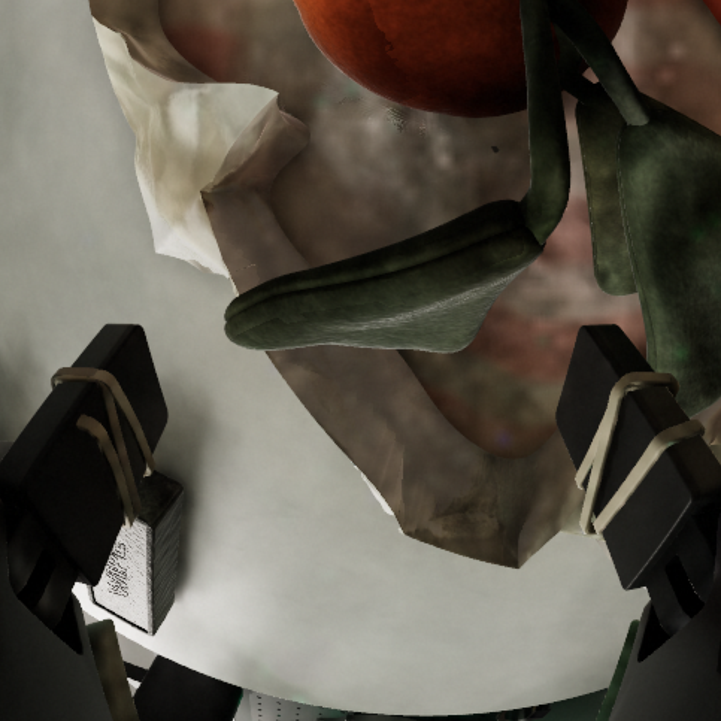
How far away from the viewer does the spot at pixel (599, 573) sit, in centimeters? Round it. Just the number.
20

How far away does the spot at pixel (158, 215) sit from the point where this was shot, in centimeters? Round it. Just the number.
14

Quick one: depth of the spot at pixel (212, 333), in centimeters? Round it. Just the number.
18

